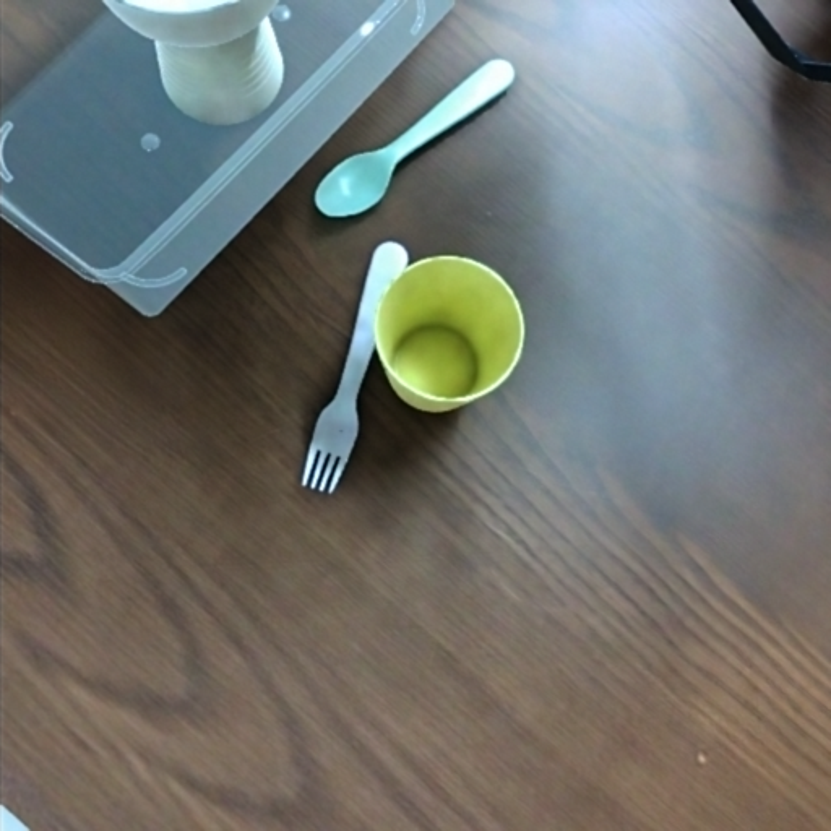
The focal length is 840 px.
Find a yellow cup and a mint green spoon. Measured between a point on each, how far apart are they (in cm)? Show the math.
Yellow cup: at (429, 315), depth ≈ 49.8 cm
Mint green spoon: at (359, 184), depth ≈ 52.4 cm
Offset across the image ≈ 9.5 cm
Depth offset = 52.4 − 49.8 = 2.6 cm
Straight-line distance = √(offset across the image² + depth offset²) = √(9.5² + 2.6²) = 9.8 cm
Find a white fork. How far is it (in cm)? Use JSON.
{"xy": [333, 419], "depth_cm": 49.5}
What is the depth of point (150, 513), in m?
0.48
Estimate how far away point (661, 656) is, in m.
0.49
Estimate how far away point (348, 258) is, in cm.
51.8
